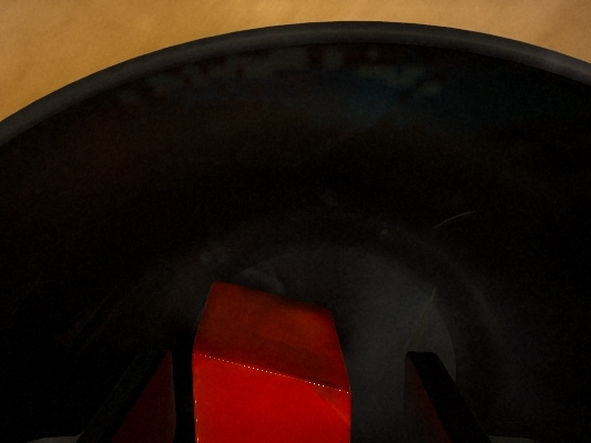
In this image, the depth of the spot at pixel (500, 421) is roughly 13.0 centimeters.
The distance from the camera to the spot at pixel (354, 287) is 12.3 centimeters.
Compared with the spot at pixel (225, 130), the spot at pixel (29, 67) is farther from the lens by 3.1 centimeters.
